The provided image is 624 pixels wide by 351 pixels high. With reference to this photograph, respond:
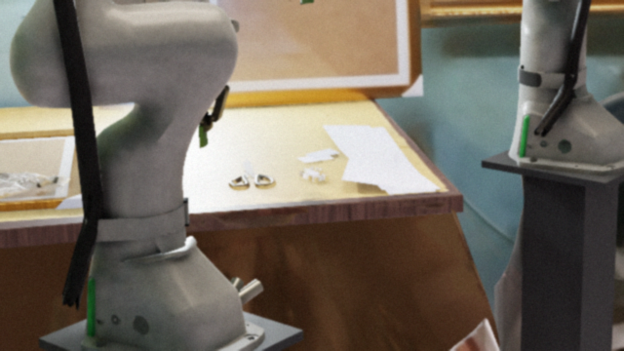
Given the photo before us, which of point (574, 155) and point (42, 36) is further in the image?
point (574, 155)

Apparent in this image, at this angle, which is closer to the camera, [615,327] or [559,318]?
[559,318]

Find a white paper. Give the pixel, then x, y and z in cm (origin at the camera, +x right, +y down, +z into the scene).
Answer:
[379,170], at (11.2, -0.9, 213.4)

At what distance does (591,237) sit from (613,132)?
0.611 ft

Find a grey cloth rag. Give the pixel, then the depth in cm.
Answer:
(9,188), 205.4 cm

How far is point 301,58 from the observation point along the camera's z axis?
8.728ft

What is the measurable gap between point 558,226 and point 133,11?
1.02 metres

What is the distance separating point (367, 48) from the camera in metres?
2.68

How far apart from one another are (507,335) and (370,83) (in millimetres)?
598

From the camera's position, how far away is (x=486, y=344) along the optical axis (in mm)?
2060

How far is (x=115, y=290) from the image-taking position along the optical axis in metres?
1.47

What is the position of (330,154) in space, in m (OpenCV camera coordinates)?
(0.032, -0.037, 2.266)

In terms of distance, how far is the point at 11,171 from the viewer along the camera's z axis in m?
2.22

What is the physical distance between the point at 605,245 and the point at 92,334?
106.5 cm

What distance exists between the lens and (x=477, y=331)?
6.787 feet

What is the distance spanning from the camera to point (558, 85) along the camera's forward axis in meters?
2.14

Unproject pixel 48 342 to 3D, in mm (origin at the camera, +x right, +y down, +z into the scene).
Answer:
(-310, 197, 1516)

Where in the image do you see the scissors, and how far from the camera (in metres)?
(232, 184), 2.088 metres

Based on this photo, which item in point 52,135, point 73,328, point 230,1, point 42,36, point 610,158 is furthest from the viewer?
point 230,1

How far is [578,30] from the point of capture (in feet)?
6.89
